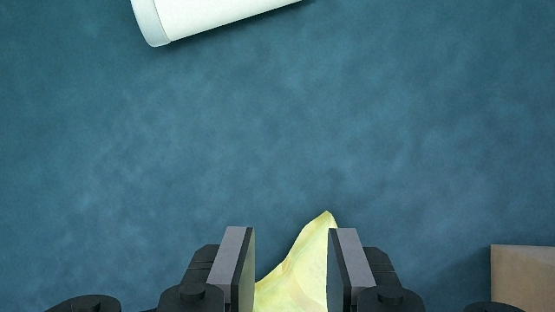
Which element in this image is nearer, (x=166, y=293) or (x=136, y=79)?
(x=166, y=293)

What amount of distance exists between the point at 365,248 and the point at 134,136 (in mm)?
293

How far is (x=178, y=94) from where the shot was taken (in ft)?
1.35

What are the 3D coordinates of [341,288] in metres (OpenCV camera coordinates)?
(0.013, 0.027, 0.124)

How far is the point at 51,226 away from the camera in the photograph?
0.42 m

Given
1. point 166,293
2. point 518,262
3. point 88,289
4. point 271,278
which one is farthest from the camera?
point 88,289

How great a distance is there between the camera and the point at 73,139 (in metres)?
0.42

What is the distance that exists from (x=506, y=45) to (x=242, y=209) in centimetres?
20.3

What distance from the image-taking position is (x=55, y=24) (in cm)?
42.3

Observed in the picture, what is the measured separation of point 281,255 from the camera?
0.40 metres

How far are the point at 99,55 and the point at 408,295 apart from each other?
354 millimetres

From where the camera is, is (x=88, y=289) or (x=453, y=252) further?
(x=88, y=289)

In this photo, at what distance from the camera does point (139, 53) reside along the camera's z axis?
416 millimetres

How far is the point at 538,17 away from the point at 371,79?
0.11m

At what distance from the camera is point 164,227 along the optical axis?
1.346 feet

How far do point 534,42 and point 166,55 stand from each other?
24.4cm

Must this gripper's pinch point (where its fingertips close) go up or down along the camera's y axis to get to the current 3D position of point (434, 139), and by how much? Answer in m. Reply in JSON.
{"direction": "up", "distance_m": 0.040}

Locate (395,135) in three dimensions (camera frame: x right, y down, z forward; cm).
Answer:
(7.8, -1.3, 39.4)

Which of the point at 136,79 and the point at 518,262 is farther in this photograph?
the point at 136,79

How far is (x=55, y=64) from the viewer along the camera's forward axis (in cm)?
42.3

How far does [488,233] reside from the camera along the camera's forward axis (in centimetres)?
38.6

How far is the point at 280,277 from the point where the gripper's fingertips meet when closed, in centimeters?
23.5

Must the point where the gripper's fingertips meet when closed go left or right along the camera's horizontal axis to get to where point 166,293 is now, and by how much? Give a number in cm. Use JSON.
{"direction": "left", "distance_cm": 2.4}

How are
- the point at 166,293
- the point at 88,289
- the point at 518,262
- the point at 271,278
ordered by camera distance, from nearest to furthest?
the point at 166,293 < the point at 518,262 < the point at 271,278 < the point at 88,289

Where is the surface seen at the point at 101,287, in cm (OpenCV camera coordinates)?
(-12.2, 9.1, 41.4)

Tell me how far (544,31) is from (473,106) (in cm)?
6.5

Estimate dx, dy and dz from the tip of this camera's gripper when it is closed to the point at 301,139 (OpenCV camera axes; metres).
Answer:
(0.013, -0.041, 0.250)
